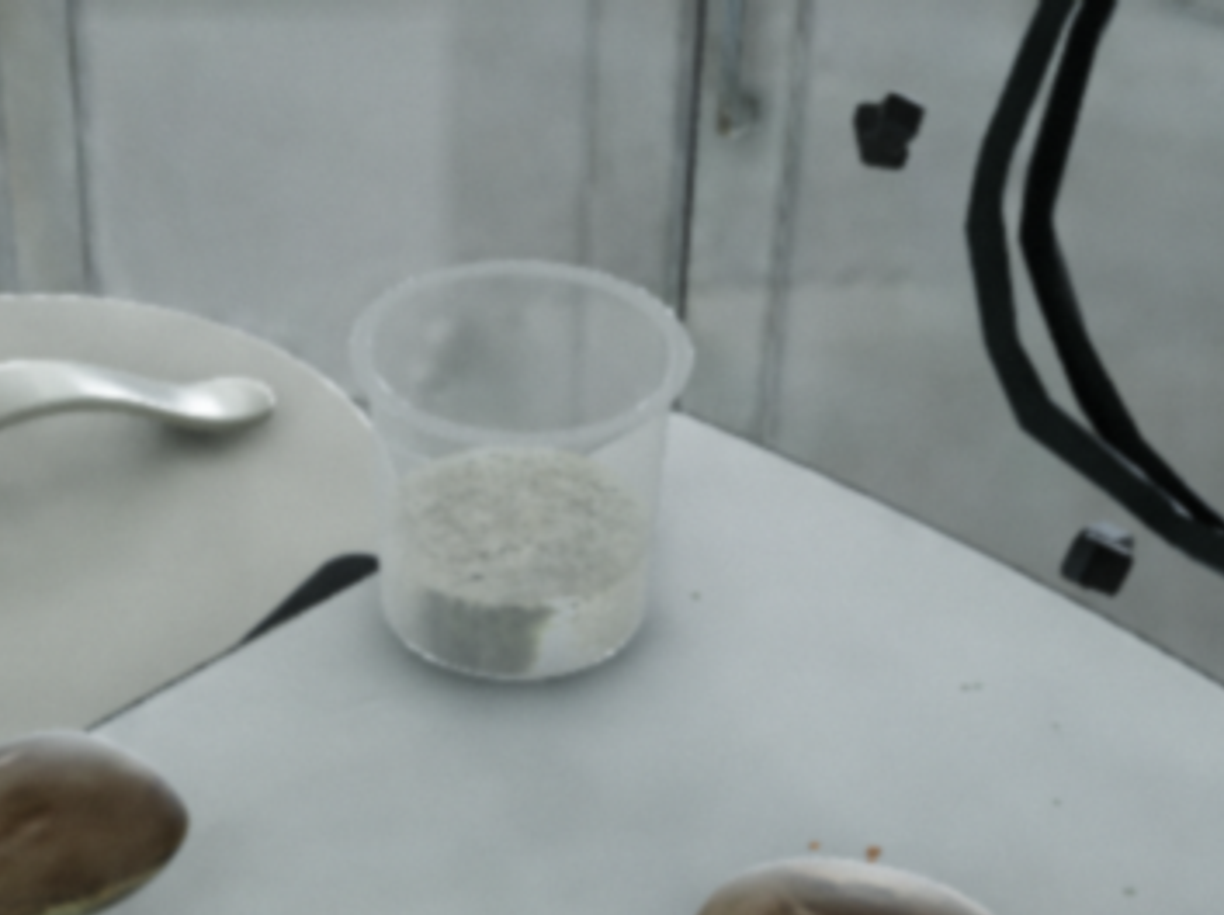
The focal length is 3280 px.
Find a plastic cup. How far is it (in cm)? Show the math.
Location: (563, 538)
Edges: (521, 260), (521, 678)
Size in pixels = 678 - 260 = 418 px
Real size: about 9.1 cm
Depth = focal length * real size / size in pixels = 3280 * 9.1 / 418 = 71.4 cm
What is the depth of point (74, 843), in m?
0.58
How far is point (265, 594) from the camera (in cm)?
79.2
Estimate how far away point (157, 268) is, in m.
2.27
